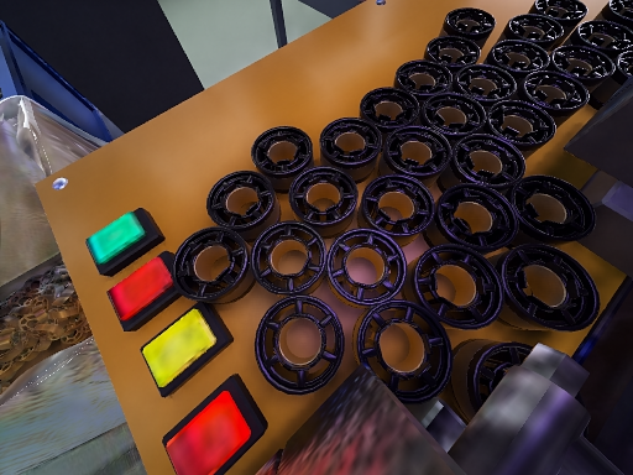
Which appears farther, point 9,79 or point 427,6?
point 9,79

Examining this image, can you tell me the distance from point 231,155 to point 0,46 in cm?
43.0

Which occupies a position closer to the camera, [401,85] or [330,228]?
[330,228]

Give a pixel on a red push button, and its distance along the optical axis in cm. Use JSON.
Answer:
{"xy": [231, 431], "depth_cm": 5.8}

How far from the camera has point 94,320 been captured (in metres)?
0.08

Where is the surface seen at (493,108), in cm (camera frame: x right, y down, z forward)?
(7.6, -5.5, 8.9)

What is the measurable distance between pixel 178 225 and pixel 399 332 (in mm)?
99

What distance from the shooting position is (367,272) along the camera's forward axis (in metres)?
0.08

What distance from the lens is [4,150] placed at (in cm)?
18.9

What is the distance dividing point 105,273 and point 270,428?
0.08 m

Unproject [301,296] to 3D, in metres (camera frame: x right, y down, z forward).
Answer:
(-0.005, 0.018, 0.064)

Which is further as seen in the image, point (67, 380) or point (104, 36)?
point (104, 36)

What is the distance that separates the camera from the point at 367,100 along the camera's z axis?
9.7 cm

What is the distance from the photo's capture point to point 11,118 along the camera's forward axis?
179 mm

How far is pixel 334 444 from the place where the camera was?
31 mm

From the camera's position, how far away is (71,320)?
0.26m

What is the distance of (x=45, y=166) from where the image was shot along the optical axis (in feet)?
0.50

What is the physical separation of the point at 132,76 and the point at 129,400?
388 mm

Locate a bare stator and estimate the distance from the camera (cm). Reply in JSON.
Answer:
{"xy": [430, 77], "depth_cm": 10.2}
